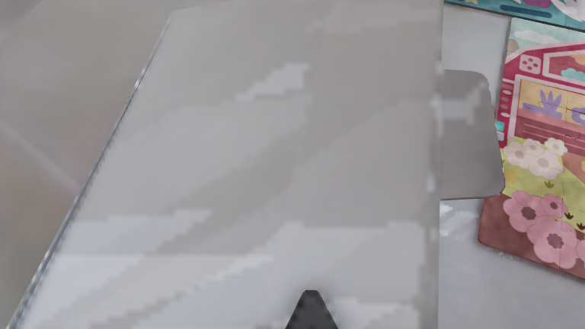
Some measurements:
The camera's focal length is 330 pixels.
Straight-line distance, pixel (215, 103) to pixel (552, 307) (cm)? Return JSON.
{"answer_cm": 24.2}
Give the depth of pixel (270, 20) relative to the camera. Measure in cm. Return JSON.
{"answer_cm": 19.4}
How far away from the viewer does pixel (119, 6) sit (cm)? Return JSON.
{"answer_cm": 33.9}
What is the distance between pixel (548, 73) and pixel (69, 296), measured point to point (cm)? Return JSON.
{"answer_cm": 37.7}
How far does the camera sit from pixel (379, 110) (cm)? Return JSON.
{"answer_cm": 13.9}
